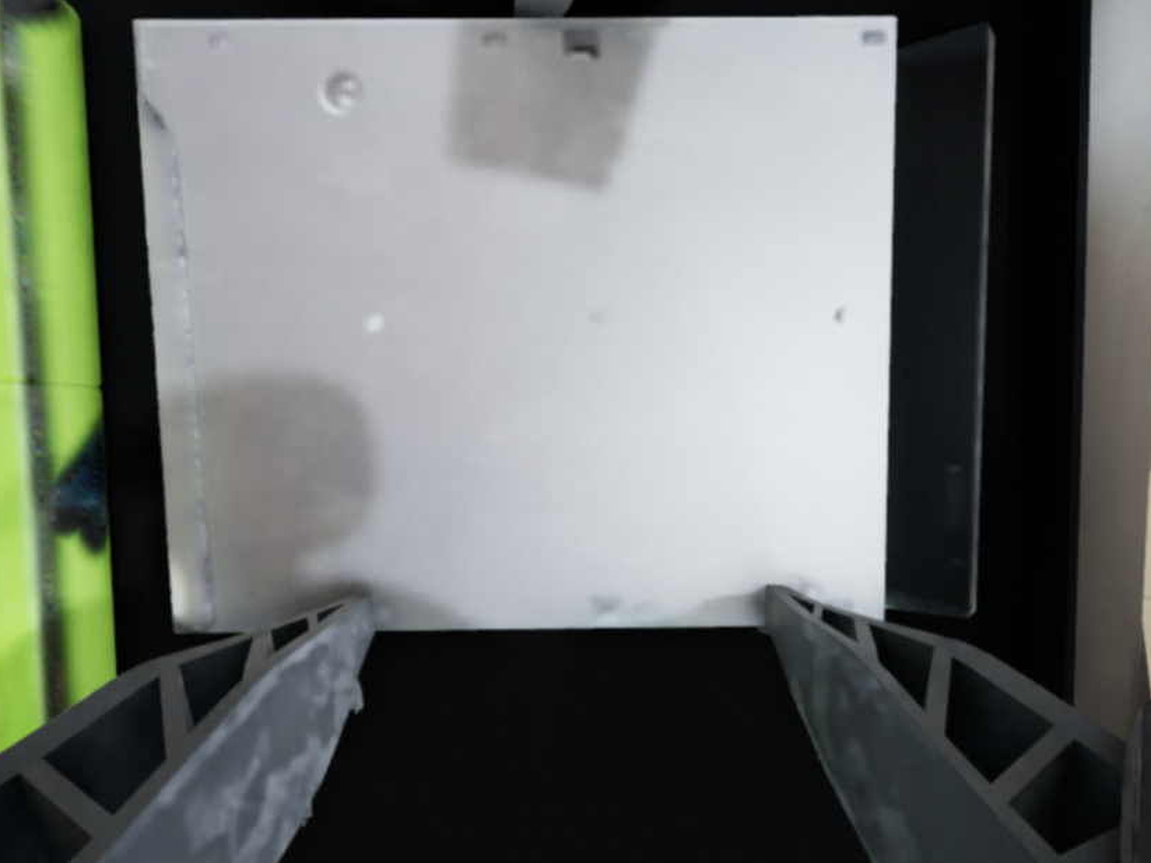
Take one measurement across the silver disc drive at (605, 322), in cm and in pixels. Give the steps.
Actual size ≈ 14.3 cm
Opposite edges: (152, 326), (985, 320)
Size in pixels = √((985 − 152)² + (326 − 320)²) = 833 px
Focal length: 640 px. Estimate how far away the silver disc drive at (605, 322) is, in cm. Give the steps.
Depth = focal length × actual size ÷ size in pixels = 640 × 14.3 ÷ 833 = 11.0 cm
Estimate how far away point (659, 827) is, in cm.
12.9
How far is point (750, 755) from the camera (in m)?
0.128
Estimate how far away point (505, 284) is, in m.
0.109
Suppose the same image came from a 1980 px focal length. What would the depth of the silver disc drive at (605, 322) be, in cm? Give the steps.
Depth = focal length × actual size ÷ size in pixels = 1980 × 14.3 ÷ 833 = 34.0 cm
